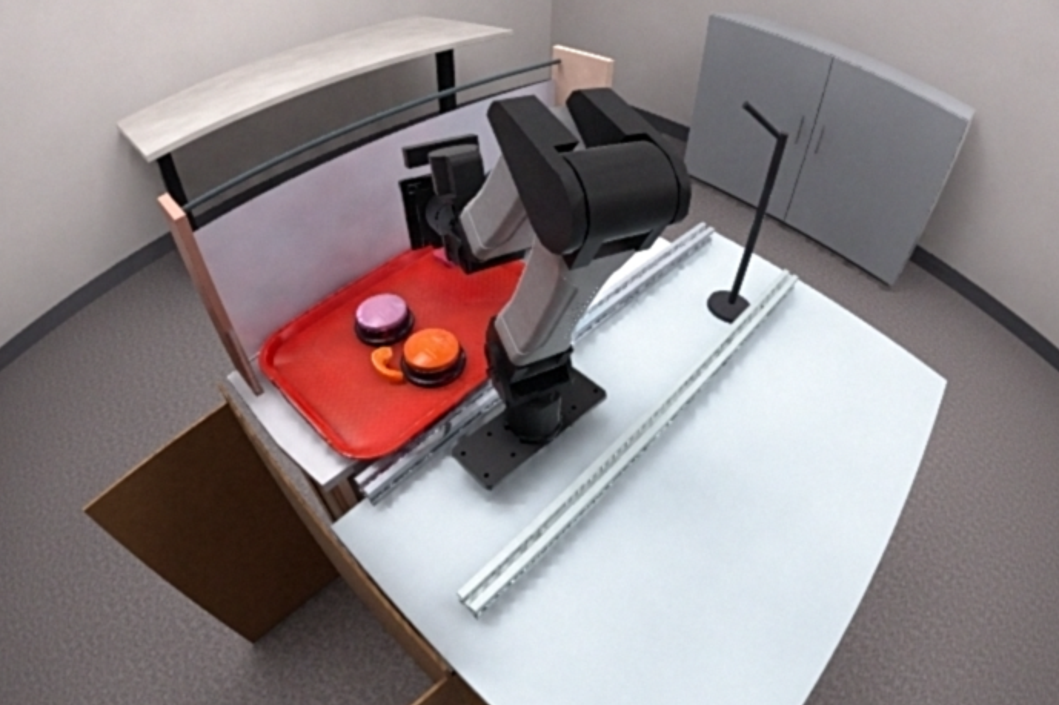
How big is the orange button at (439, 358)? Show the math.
Actual size ≈ 8.5 cm
Endpoints: (401, 358), (466, 358)
Size in the image = 466 - 401 = 65 px
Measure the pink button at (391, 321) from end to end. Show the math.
Actual size ≈ 8.3 cm
Endpoints: (355, 321), (414, 321)
Size in the image = 414 - 355 = 59 px
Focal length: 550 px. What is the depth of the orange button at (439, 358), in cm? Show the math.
Depth = focal length × actual size / size in the image = 550 × 8.5 / 65 = 71.9 cm
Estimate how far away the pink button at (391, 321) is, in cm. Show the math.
Depth = focal length × actual size / size in the image = 550 × 8.3 / 59 = 77.4 cm
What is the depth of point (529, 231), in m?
0.474
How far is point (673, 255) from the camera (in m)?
0.889
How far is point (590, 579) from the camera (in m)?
0.581
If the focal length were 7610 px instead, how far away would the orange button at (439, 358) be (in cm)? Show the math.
Depth = focal length × actual size / size in the image = 7610 × 8.5 / 65 = 995.2 cm
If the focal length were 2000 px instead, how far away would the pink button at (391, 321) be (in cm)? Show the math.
Depth = focal length × actual size / size in the image = 2000 × 8.3 / 59 = 281.4 cm
